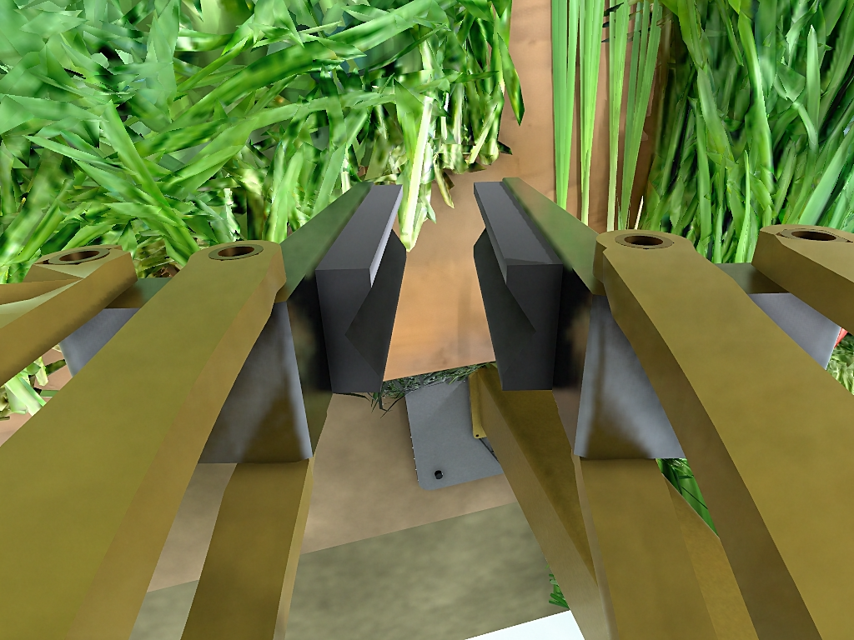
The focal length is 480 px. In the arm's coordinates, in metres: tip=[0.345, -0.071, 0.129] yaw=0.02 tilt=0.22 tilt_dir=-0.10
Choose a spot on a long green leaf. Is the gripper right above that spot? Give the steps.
Long green leaf: at (590, 72)
Where the gripper would land: (383, 159)
Gap right in the picture: about 0.150 m
Gap up in the picture: about 0.034 m
Picture right, in the arm's axes = (cos(yaw), sin(yaw)) = (cos(0.02), sin(0.02)) = (1.000, 0.020)
Picture up, in the arm's axes = (-sin(yaw), cos(yaw)) = (-0.020, 1.000)
Move = gap right * picture right + gap up * picture up = 0.150 * (1.000, 0.020) + 0.034 * (-0.020, 1.000) = (0.149, 0.037) m
New position = tip + move = (0.345, -0.071) + (0.149, 0.037) = (0.494, -0.034) m
Distance to move = sqrt(0.149^2 + 0.037^2) = 0.154 m
Lined up (within 0.02 m)? 0.154 >= 0.02, so no
